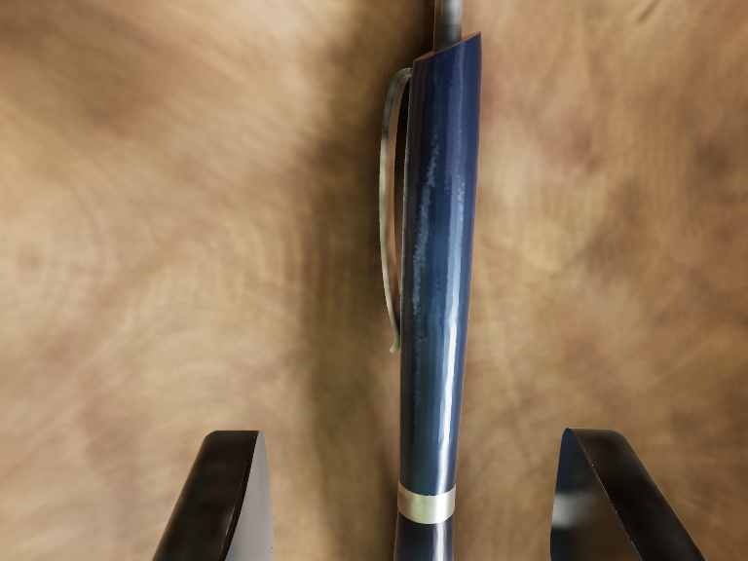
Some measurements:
In which lateral direction, left or right, does the spot at pixel 746,11 sit relative to the gripper? right
Give the along-axis distance from the fingertip plane to the spot at pixel 667,212. Write numbers in words. forty millimetres
From fingertips to the pen at 446,283, what's the distance? Write numbers in words. thirty-five millimetres
